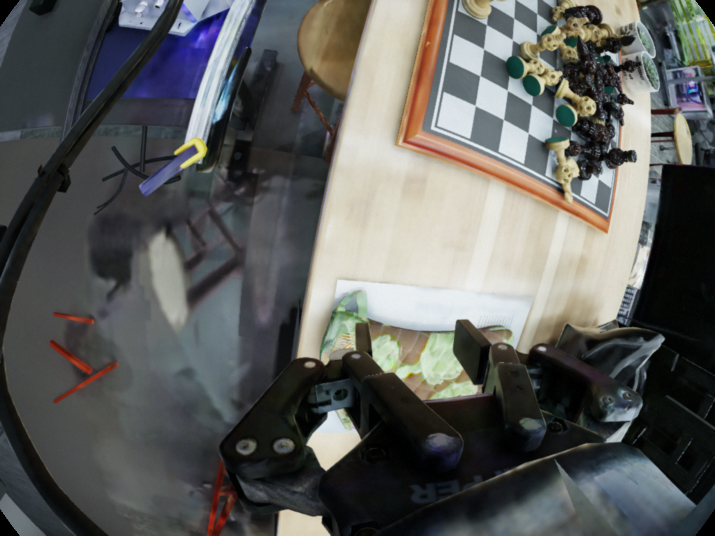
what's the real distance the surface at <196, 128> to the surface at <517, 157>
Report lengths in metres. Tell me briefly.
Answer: Straight line: 0.406 m.
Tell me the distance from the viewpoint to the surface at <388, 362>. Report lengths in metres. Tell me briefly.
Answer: The surface at <388, 362> sits about 0.323 m away.
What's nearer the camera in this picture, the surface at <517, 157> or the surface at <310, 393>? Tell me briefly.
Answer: The surface at <310, 393> is closer to the camera.
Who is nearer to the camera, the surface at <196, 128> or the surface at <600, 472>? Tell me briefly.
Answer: Looks like the surface at <600, 472>.
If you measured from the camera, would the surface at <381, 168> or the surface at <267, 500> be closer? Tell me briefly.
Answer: The nearer one is the surface at <267, 500>.
